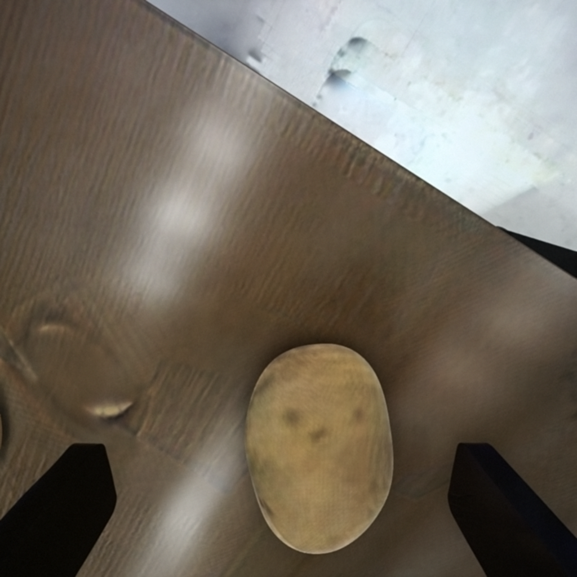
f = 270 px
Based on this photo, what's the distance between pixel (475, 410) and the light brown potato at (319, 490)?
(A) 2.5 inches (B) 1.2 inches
A
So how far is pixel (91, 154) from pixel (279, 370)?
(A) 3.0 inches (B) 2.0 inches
A
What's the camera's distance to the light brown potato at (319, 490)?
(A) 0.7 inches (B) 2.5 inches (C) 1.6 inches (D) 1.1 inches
B
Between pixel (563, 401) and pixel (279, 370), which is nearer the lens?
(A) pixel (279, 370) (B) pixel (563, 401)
A
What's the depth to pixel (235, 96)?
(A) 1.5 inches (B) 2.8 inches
B
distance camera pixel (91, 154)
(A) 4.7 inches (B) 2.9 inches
B
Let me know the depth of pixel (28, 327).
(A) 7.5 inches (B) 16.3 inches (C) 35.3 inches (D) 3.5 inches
D
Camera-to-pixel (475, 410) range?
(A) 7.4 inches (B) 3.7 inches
B
